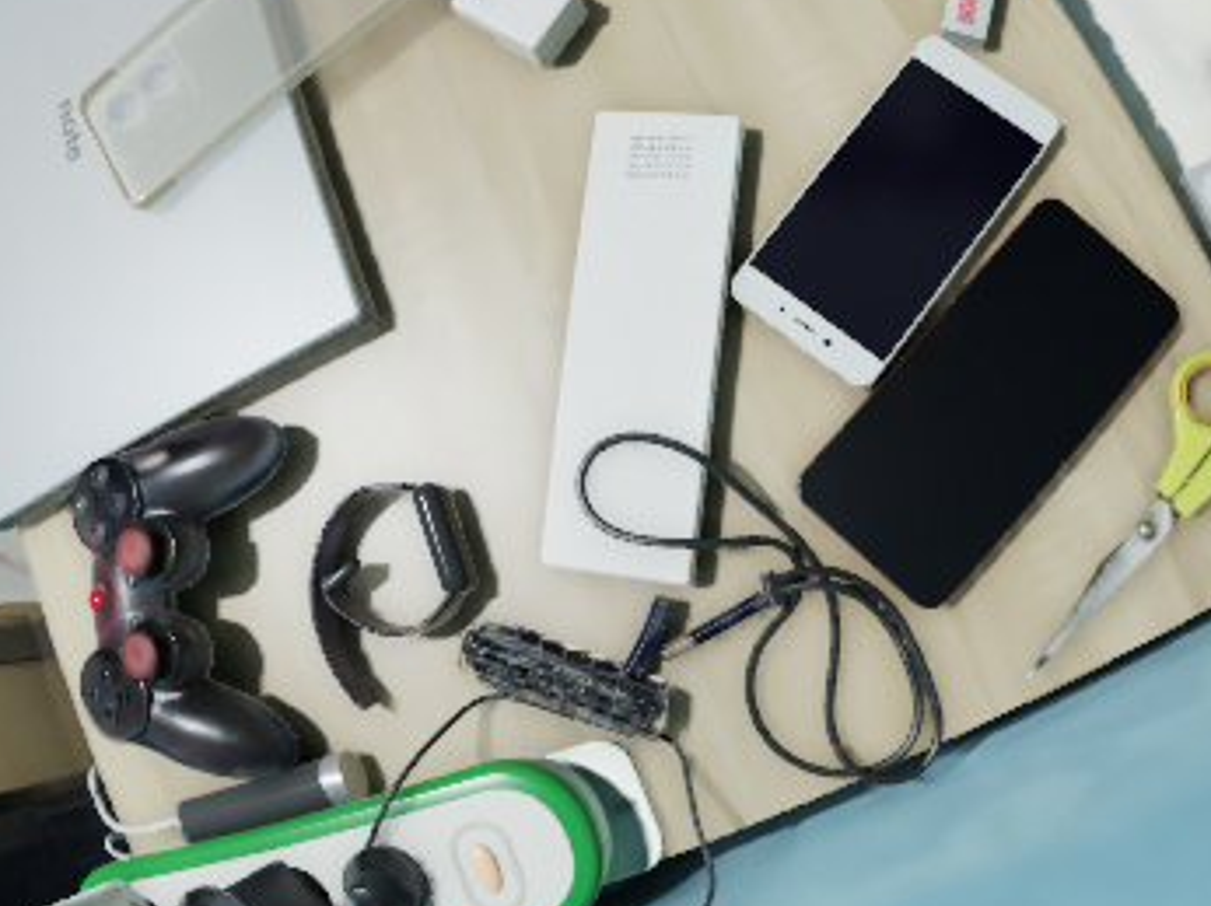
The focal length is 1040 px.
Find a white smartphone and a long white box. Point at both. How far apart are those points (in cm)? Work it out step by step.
White smartphone: at (957, 176), depth ≈ 39.4 cm
Long white box: at (656, 260), depth ≈ 40.1 cm
Difference across the image ≈ 12.5 cm
Depth difference = 40.1 - 39.4 = 0.7 cm
Total distance = √(difference across the image² + depth difference²) = √(12.5² + 0.7²) = 12.5 cm
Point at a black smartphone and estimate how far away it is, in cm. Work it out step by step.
Location: (908, 501)
Opposite edges: (917, 339), (1063, 467)
Apparent span = √((1063 - 917)² + (467 - 339)²) = 194 px
True span ≈ 7.5 cm
Distance from the camera = focal length × true span / apparent span = 1040 × 7.5 / 194 = 40.2 cm
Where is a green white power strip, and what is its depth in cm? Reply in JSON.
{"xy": [512, 862], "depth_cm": 36.7}
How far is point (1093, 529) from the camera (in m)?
0.384
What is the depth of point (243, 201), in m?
0.423
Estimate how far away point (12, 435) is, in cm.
43.3
